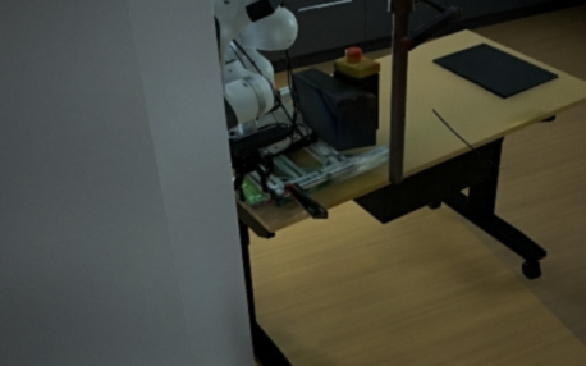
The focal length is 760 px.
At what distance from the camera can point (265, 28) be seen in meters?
1.853

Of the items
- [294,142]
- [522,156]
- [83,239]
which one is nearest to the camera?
[83,239]

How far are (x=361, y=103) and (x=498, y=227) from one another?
1.030m

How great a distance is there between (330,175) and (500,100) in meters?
0.684

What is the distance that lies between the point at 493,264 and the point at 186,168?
6.882ft

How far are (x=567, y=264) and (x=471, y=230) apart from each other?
37.9 centimetres

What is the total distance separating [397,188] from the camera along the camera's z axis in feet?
7.259

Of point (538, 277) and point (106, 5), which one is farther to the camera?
point (538, 277)

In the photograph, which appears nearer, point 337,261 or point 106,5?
point 106,5

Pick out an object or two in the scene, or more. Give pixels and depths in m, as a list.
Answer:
- closed laptop (490, 60): 2.538 m

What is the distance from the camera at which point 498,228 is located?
108.29 inches

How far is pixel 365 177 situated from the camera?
6.628 ft

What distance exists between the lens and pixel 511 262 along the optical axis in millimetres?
2798

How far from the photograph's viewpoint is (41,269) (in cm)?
81.1

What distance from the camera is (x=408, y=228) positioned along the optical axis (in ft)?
9.856

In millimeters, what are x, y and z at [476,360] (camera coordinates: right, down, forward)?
(588, 568, 2417)

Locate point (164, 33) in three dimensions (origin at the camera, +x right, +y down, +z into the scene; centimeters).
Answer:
(-13.9, -16.1, 81.9)

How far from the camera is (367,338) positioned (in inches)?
99.28
